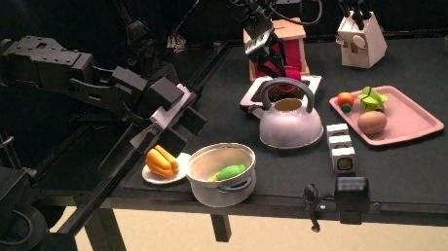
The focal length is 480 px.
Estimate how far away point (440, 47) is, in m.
1.234
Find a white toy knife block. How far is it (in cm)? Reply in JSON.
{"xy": [348, 59], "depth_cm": 118.8}
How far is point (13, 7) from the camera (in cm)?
89.6
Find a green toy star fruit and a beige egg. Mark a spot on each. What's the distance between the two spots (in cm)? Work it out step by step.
Green toy star fruit: pixel (368, 102), depth: about 94.9 cm
Beige egg: pixel (371, 119), depth: about 87.5 cm
Gap across the image: about 3.5 cm
Depth gap = 94.9 - 87.5 = 7.4 cm
Total distance = sqrt(gap across the image^2 + depth gap^2) = sqrt(3.5^2 + 7.4^2) = 8.2 cm
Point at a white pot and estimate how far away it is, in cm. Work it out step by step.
Position in the image: (219, 156)
Edges: (186, 175), (254, 175)
Span in pixels = 254 - 186 = 68 px
Real span: about 11.0 cm
Depth = focal length * real span / span in pixels = 480 * 11.0 / 68 = 77.6 cm
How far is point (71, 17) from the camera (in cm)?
112.4
